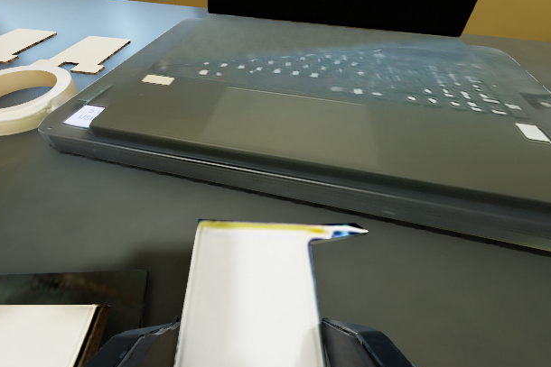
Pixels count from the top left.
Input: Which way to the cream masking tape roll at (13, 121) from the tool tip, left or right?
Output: left
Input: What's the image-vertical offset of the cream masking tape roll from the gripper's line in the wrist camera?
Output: up by 10.6 cm
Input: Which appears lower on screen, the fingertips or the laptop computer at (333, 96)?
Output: the fingertips
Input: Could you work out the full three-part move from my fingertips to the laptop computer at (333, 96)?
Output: right by 7.0 cm, then up by 12.7 cm, then forward by 11.6 cm
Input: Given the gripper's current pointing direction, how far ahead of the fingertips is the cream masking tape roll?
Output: 11.6 cm
